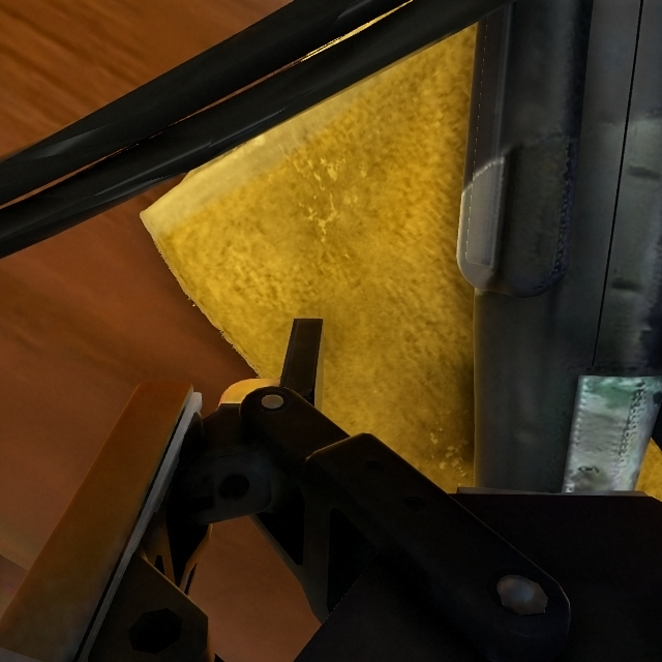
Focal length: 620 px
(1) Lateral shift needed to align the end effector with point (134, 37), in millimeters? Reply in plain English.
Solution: The arm's lateral step to align the jaws with point (134, 37) is 97 millimetres to the left.
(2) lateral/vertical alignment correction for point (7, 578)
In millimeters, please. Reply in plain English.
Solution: Aligning the claw with point (7, 578) in the gripper's own frame takes 161 millimetres to the left and 114 millimetres down.
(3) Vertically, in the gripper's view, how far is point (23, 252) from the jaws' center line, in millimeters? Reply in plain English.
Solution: The vertical component of point (23, 252)'s offset from the gripper axis, in the wrist image, is 10 millimetres up.
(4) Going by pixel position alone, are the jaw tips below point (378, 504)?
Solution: No.
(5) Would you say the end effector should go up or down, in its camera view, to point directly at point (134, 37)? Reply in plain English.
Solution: Pointing the TCP at point (134, 37) means moving it in the image up.
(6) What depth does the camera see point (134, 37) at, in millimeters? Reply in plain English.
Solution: The depth of point (134, 37) is 186 millimetres.
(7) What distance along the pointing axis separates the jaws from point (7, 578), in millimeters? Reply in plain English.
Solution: The approach-axis offset between the TCP and point (7, 578) is 17 millimetres.
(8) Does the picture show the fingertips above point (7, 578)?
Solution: Yes.
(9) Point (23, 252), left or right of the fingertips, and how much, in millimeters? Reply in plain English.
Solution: Compared with the fingertips, point (23, 252) sits off to the side by 137 millimetres to the left.
